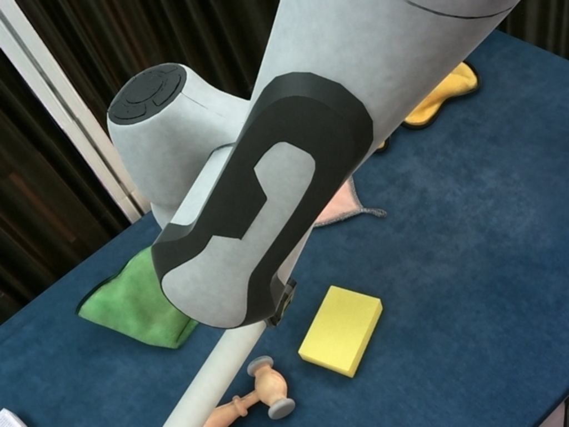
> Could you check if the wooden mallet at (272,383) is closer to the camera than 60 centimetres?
no
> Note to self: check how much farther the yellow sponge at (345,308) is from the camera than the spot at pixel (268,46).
48.7 centimetres
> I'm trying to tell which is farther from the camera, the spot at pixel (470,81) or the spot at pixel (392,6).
the spot at pixel (470,81)
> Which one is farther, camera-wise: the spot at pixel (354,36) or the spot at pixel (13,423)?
the spot at pixel (13,423)
